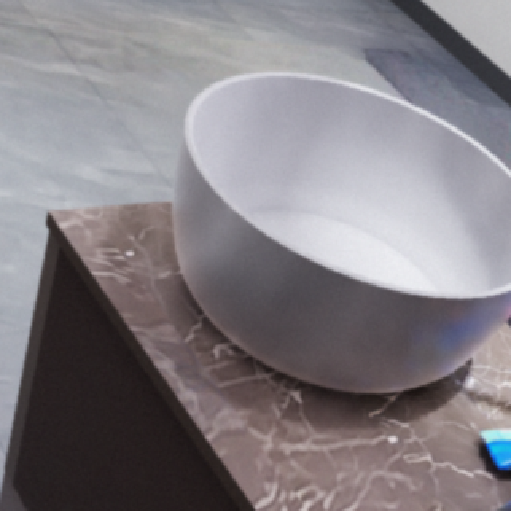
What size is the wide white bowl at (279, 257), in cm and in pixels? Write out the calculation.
True span ~ 27.7 cm
Opposite edges: (178, 154), (507, 318)
Span in pixels = sqrt((507 - 178)**2 + (318 - 154)**2) = 368 px
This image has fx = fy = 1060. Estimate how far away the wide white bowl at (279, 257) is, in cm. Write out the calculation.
Depth = focal length * true span / span in pixels = 1060 * 27.7 / 368 = 79.8 cm
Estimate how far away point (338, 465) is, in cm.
78.5
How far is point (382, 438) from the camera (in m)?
0.825
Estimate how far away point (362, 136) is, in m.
0.999
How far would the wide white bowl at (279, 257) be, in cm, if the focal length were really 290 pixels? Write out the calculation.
Depth = focal length * true span / span in pixels = 290 * 27.7 / 368 = 21.8 cm
